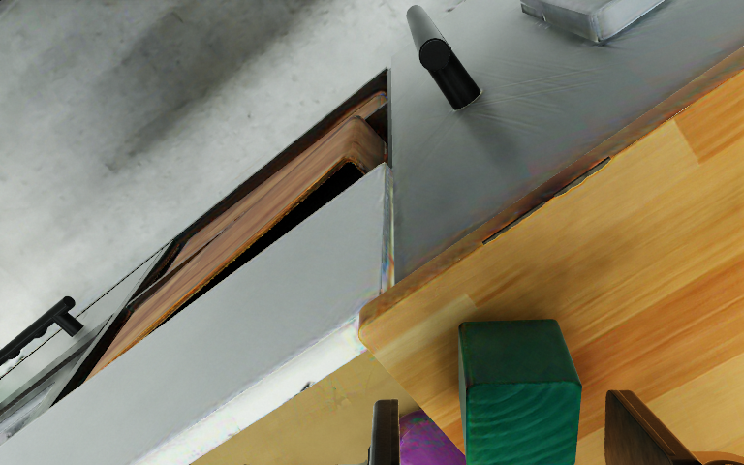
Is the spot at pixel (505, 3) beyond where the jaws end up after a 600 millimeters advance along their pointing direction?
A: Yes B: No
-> B
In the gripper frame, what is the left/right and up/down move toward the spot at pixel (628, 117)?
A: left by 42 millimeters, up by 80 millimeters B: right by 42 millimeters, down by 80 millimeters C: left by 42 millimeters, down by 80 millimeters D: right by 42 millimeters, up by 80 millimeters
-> D
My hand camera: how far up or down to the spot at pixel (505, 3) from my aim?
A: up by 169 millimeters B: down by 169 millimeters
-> A
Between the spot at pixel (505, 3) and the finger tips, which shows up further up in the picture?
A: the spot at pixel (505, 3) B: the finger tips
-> A
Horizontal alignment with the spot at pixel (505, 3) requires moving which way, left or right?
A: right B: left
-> A
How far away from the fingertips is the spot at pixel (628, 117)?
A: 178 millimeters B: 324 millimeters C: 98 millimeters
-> C
